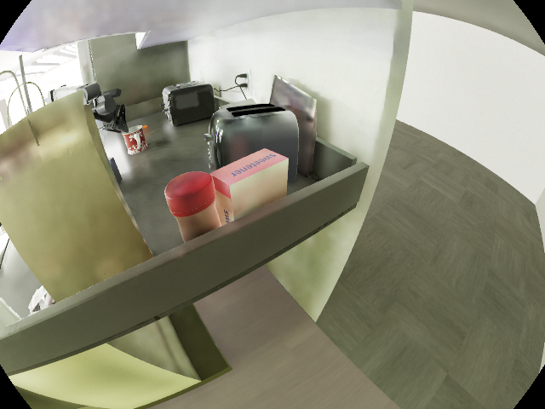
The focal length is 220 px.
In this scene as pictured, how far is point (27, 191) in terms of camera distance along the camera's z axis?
17.5 centimetres

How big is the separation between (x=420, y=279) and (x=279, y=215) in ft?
4.809

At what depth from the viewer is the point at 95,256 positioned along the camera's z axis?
0.288 m

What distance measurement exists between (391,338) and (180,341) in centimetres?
114.4

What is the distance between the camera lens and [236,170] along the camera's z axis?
319 millimetres

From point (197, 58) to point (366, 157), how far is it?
1.202 meters

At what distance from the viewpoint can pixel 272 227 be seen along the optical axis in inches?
14.35

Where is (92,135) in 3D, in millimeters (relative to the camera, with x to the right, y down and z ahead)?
(-299, -114, 262)

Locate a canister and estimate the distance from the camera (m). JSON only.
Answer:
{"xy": [187, 207], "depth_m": 0.274}

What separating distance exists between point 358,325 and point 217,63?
1.588 meters

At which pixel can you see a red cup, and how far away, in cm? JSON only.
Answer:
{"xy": [134, 145], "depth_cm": 72.9}

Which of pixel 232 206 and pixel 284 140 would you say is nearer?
pixel 232 206

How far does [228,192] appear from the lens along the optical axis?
11.83 inches

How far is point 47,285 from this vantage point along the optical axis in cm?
22.2

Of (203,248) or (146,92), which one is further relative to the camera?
(146,92)

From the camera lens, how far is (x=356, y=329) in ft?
3.378

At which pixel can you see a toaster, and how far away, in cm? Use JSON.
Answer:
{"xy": [179, 111], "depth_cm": 90.8}

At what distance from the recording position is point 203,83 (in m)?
0.921

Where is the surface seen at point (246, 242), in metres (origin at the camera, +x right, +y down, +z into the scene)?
(-0.041, 0.060, 0.342)

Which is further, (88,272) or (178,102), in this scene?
(178,102)
